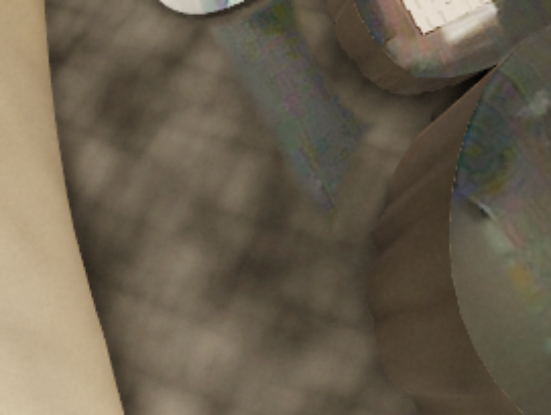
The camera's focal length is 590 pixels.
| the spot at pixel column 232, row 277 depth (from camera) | 298 mm |
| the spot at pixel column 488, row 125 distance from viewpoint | 207 mm |
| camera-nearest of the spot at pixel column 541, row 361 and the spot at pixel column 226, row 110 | The spot at pixel column 541, row 361 |
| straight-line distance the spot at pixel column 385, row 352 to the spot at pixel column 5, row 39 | 249 mm |
